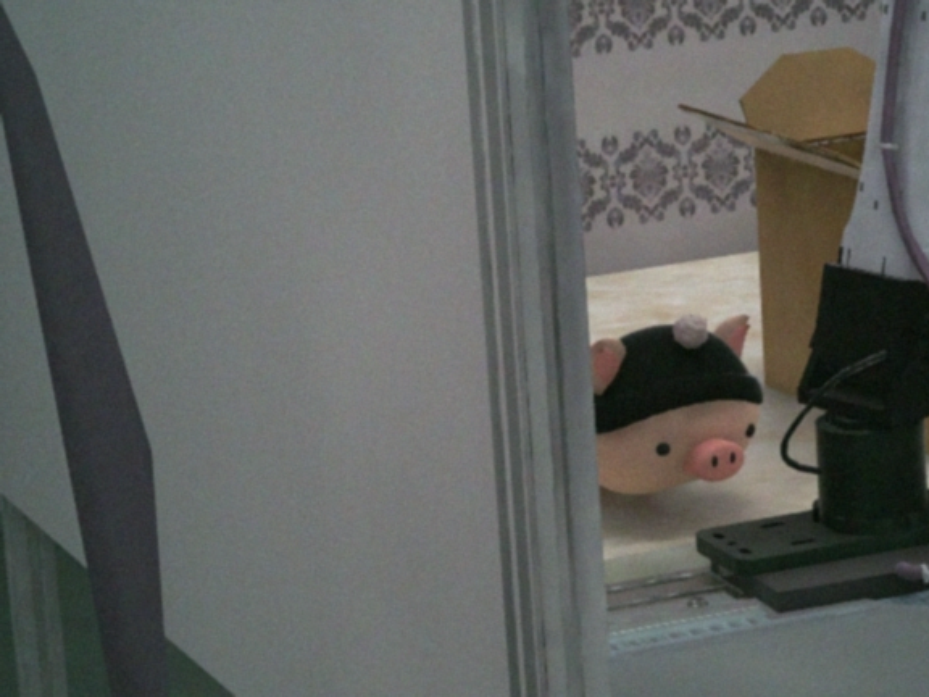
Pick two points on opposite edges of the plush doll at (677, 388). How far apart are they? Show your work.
Physical size ~ 9.5 cm
Endpoints: (673, 324), (683, 483)
Size in pixels = sqrt((683 - 673)**2 + (483 - 324)**2) = 159 px
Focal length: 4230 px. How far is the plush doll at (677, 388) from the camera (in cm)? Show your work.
Distance = focal length * physical size / size in pixels = 4230 * 9.5 / 159 = 252.7 cm
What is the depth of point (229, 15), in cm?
233.3
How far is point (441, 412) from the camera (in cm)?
210.8
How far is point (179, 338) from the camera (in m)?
2.516
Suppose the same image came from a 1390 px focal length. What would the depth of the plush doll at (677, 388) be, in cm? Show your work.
Distance = focal length * physical size / size in pixels = 1390 * 9.5 / 159 = 83.1 cm
